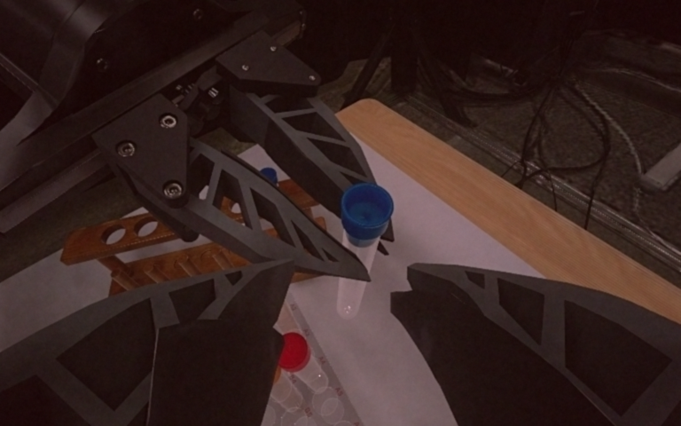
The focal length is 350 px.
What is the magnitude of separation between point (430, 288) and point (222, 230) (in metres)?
0.068

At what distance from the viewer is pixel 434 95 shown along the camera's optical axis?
4.996 feet

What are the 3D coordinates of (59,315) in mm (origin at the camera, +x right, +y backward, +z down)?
(-304, -376, 111)

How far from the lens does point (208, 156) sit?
11.7cm

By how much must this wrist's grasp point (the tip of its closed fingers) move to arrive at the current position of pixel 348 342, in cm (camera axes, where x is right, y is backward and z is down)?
(0.5, -23.6, 10.1)

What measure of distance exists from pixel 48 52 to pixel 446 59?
1545 millimetres

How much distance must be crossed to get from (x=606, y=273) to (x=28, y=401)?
448mm

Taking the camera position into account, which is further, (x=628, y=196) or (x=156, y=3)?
(x=628, y=196)

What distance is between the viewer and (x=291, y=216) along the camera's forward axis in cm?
11.7

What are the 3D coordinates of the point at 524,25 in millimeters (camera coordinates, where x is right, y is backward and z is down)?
(701, -1325, -715)

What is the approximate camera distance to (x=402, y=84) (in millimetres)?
1483

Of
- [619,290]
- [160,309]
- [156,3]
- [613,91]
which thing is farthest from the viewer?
[613,91]

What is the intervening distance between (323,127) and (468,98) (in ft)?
5.025

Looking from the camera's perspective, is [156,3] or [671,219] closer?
[156,3]

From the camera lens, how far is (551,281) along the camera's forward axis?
0.203 ft

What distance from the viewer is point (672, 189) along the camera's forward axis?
110.0 cm

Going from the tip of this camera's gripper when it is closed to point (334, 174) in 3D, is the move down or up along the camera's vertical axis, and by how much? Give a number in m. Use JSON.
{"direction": "up", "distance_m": 0.035}

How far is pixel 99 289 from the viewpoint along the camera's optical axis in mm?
391

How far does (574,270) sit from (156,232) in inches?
16.51

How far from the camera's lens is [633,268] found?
14.20 inches

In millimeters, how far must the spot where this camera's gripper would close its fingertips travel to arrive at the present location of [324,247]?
31

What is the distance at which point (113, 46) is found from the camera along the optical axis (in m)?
0.106

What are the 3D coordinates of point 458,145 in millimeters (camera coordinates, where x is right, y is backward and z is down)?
(450, -1323, -255)

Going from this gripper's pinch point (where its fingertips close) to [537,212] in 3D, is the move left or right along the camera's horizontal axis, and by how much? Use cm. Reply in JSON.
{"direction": "right", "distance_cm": 23.3}

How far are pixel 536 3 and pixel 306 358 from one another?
153.1 centimetres

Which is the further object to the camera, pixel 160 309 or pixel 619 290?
pixel 619 290

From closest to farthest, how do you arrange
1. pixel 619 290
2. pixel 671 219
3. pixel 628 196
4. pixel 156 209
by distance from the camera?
pixel 156 209, pixel 619 290, pixel 671 219, pixel 628 196
